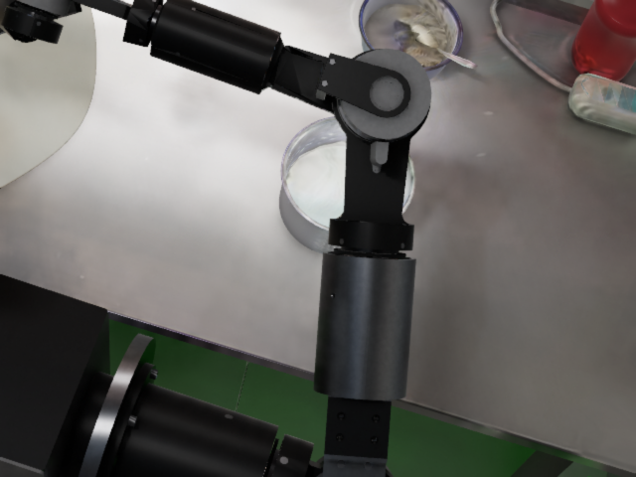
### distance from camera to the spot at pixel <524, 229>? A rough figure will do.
1.7 m

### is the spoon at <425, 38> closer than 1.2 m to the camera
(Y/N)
N

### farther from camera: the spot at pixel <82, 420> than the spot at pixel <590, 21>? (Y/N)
N

